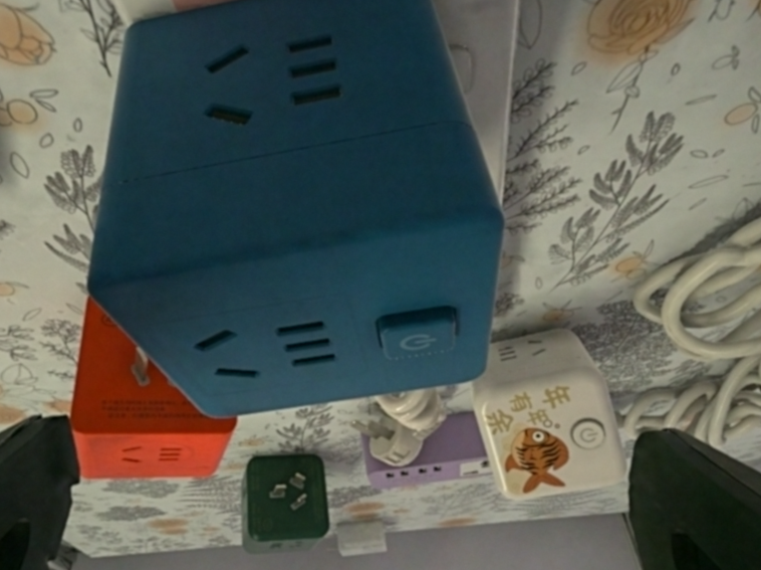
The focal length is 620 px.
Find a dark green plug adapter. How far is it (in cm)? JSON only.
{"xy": [294, 494], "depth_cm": 43.3}
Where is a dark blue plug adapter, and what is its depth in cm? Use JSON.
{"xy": [332, 252], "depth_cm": 8.3}
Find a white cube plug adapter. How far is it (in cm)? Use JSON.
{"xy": [539, 396], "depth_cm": 26.9}
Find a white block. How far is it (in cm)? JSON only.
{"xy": [371, 529], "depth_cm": 65.6}
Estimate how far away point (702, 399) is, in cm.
39.7
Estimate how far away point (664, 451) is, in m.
0.083
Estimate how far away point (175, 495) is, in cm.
52.5
